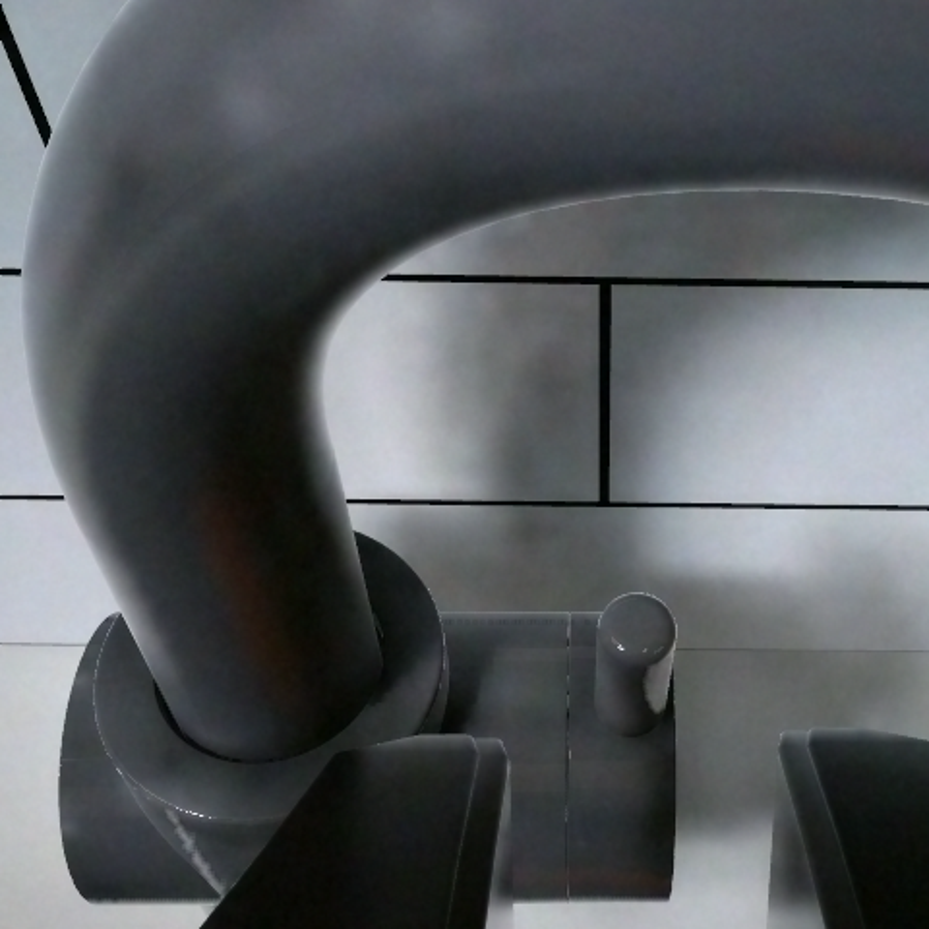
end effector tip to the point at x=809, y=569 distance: 7.4cm
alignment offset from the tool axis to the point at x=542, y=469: Left by 1.1cm / up by 0.8cm
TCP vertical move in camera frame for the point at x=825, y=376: Up
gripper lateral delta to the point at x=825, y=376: Right by 2.0cm
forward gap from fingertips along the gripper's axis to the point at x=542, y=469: 5.9cm
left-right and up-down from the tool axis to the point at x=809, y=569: Right by 2.2cm / down by 1.0cm
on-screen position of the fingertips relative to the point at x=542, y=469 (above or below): Below
